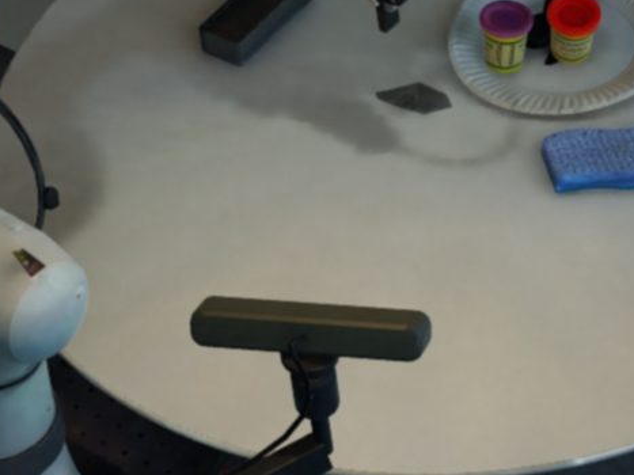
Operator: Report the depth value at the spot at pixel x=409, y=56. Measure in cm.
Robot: 294
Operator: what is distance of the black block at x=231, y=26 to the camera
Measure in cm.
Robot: 295
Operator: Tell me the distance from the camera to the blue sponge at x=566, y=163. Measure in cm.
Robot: 278
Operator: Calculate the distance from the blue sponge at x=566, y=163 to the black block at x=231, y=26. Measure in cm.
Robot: 39
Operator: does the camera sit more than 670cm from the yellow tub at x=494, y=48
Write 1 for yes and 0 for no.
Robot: 0
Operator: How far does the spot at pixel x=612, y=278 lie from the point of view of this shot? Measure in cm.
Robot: 270
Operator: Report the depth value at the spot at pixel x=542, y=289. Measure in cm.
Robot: 269
